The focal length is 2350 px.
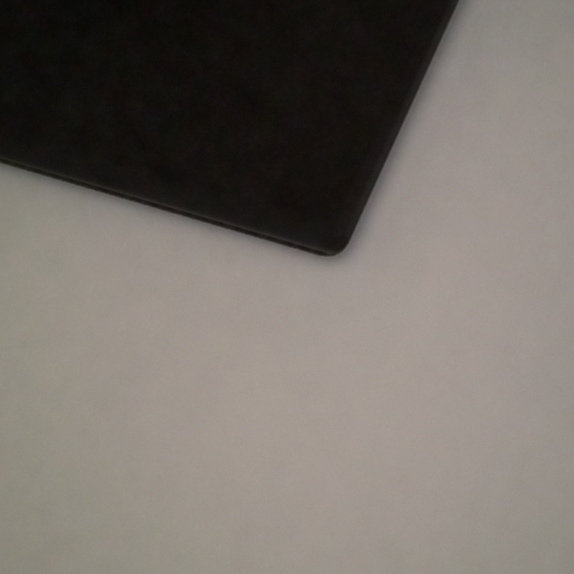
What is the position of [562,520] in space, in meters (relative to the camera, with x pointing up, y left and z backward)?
(-0.058, -0.068, -0.581)

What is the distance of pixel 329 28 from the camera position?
0.663 meters

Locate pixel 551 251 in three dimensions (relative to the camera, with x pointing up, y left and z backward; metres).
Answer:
(0.010, -0.071, -0.628)

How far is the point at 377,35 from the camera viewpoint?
661mm

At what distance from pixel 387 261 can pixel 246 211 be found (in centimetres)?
4.0

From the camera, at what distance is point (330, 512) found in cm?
58.5

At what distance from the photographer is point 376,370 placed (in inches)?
23.96

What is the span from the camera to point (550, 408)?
23.62 inches

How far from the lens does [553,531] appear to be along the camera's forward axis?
0.580 metres

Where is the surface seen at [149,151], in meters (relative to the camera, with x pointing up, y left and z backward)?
(0.037, 0.037, -0.640)

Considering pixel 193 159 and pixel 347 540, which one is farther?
pixel 193 159

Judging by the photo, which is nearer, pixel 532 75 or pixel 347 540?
pixel 347 540

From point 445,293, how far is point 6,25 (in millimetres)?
150

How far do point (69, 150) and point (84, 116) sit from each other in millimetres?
12

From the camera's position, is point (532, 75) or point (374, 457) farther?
point (532, 75)

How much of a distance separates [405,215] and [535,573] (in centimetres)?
11.3

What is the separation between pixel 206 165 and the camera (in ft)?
2.089

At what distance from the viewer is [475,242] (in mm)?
631

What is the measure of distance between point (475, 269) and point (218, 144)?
7.8 cm

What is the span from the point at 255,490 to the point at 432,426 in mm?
48

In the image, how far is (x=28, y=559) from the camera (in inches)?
22.86
